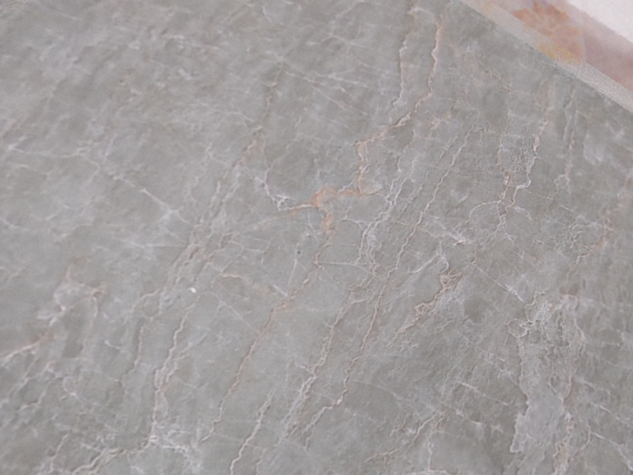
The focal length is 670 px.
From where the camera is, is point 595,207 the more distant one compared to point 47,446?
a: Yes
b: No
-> a
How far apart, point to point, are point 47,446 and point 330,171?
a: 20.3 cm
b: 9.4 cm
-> a
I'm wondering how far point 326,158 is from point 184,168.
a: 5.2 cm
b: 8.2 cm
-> b
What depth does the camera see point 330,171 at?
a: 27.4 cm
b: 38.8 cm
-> b
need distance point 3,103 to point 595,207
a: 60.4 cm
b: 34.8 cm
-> b
